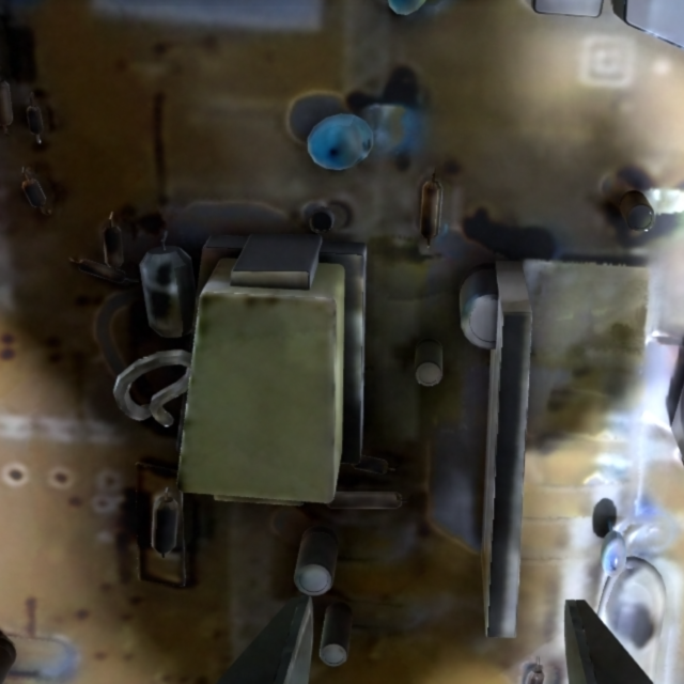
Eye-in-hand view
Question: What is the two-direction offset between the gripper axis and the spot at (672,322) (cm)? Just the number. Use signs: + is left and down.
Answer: (-3.7, -2.8)

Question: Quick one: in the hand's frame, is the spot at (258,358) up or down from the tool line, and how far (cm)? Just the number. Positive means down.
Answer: -3.2

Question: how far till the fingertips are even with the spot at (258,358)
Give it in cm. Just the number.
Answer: 1.6

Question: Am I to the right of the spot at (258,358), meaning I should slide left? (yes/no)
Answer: yes

